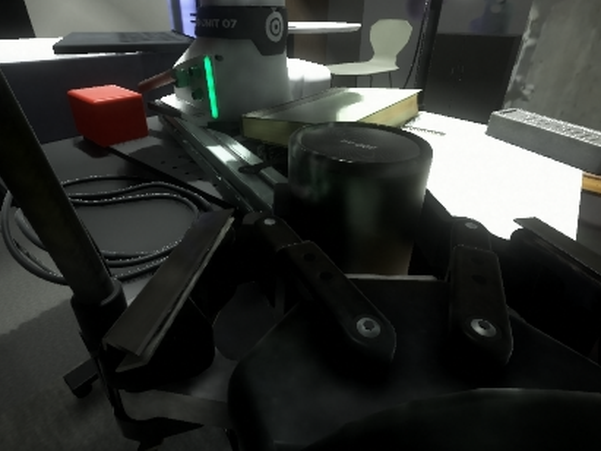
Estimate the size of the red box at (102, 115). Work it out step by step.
True span ≈ 11.0 cm
Edge pixels: (74, 121), (144, 108)
Span in pixels = sqrt((144 - 74)^2 + (121 - 108)^2) = 71 px
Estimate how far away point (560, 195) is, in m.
0.29
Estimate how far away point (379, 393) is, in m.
0.07
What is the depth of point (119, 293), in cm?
20.5
